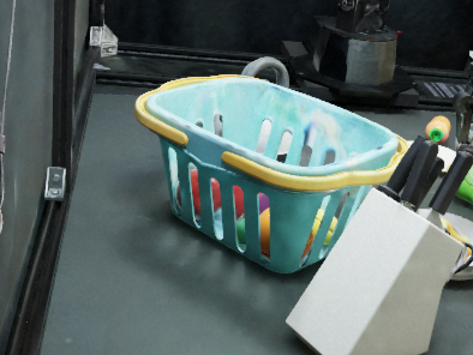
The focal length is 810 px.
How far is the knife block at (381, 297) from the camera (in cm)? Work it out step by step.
Physical span ≈ 11.1 cm
Edge pixels: (324, 260), (432, 330)
Span in the image = √((432 - 324)² + (330 - 260)²) = 129 px
Depth = focal length · physical span / span in the image = 810 · 11.1 / 129 = 69.7 cm
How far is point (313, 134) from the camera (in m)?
0.895
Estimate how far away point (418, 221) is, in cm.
64.5
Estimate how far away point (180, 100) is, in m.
0.879
